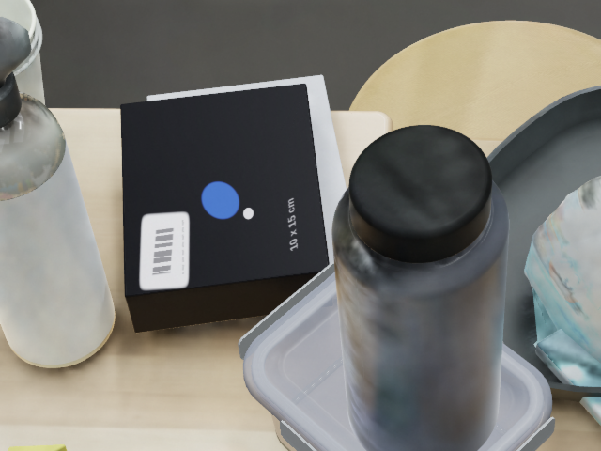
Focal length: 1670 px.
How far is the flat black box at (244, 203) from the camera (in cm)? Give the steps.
True size ≈ 12.5 cm
Edge pixels: (123, 219), (321, 194)
Size in pixels = √((321 - 123)² + (219 - 194)²) = 200 px
Depth = focal length × true size / size in pixels = 1670 × 12.5 / 200 = 104.4 cm
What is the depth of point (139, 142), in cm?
108.2
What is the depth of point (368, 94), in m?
1.424
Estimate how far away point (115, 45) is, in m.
2.565
